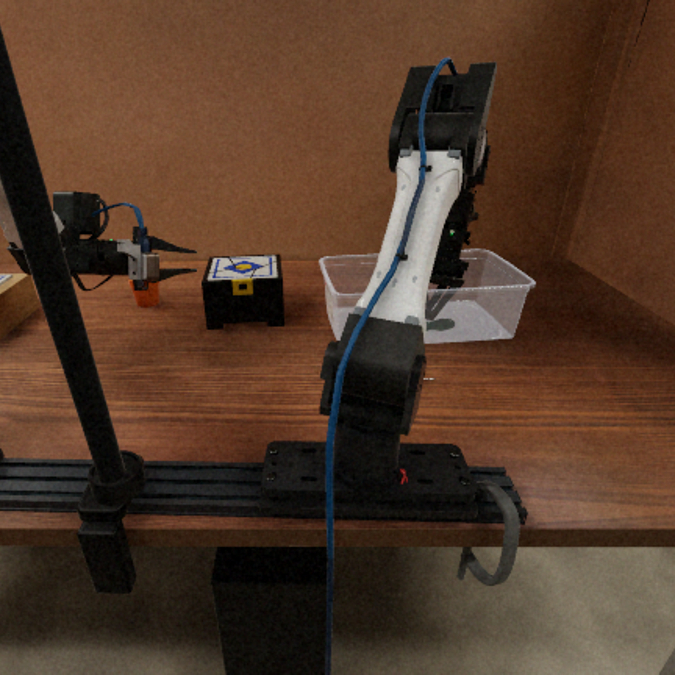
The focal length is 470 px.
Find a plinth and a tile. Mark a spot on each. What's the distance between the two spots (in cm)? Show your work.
Plinth: at (230, 294), depth: about 80.7 cm
Tile: at (232, 266), depth: about 86.2 cm
Difference across the image: about 5.7 cm
Depth difference = 86.2 - 80.7 = 5.5 cm
Total distance = sqrt(difference across the image^2 + depth difference^2) = sqrt(5.7^2 + 5.5^2) = 7.9 cm
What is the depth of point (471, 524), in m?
0.449
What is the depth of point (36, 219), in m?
0.309
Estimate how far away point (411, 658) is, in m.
1.033
